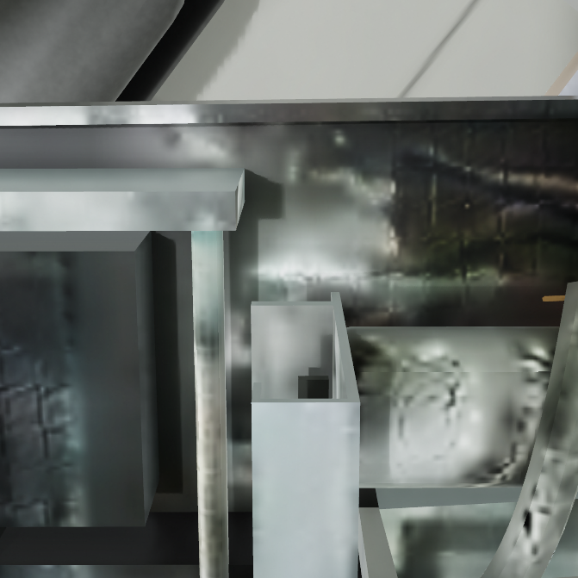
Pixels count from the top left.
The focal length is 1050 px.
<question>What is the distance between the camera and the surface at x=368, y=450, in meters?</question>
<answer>0.158 m.</answer>
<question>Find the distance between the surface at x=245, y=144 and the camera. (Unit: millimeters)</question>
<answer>220 mm.</answer>
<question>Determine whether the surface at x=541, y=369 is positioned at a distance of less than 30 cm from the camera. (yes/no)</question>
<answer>Yes.</answer>
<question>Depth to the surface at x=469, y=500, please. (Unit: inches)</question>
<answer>7.1 in.</answer>
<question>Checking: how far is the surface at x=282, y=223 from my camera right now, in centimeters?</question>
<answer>22.3 cm.</answer>
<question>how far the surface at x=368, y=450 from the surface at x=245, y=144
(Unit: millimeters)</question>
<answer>85 mm.</answer>
